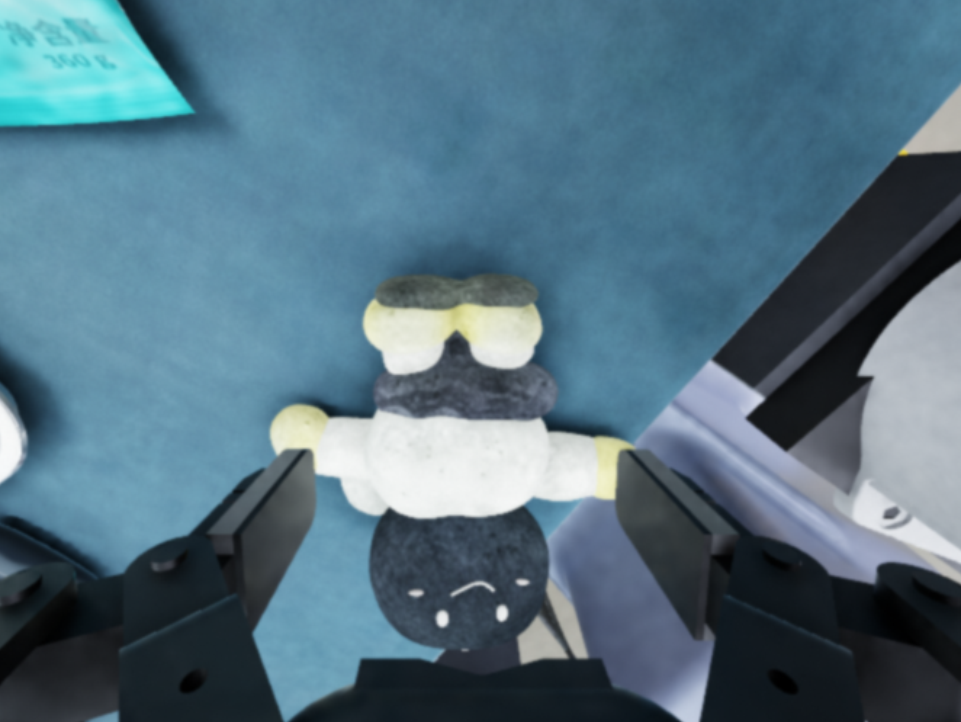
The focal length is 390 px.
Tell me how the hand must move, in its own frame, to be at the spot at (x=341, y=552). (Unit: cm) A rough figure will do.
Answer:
left 7cm, down 12cm, forward 11cm
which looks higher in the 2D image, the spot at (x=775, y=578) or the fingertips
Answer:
the fingertips
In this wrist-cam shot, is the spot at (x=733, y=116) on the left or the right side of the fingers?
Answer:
right
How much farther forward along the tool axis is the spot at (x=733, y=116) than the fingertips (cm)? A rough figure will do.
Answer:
6cm
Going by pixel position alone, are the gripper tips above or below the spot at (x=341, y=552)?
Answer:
above
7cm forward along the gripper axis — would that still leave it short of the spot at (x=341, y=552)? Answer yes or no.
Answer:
yes
